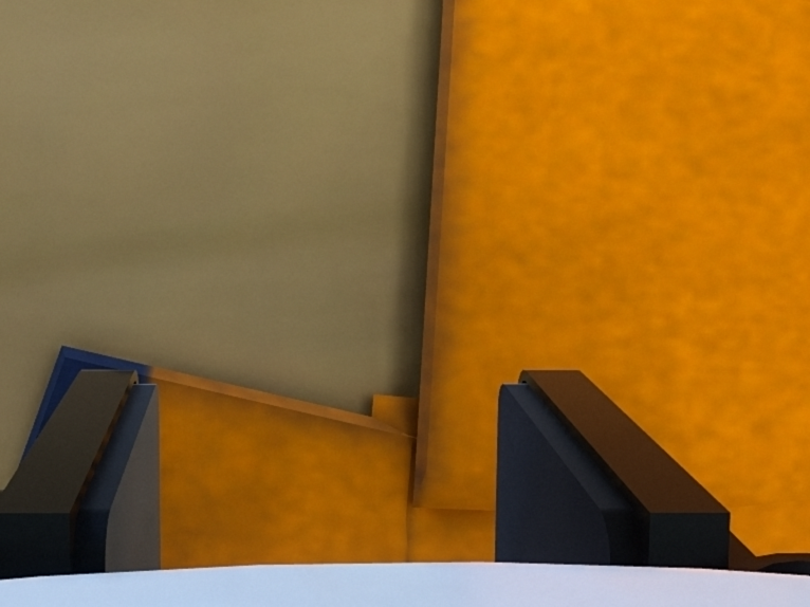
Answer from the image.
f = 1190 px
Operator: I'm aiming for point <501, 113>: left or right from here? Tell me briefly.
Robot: Right!
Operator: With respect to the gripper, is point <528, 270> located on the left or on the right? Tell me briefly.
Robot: Right.
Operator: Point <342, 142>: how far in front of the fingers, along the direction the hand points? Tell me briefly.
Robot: Point <342, 142>: 2.5 inches.
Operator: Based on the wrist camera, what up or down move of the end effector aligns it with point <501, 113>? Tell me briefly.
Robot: Moving 1.5 inches up aligns it.
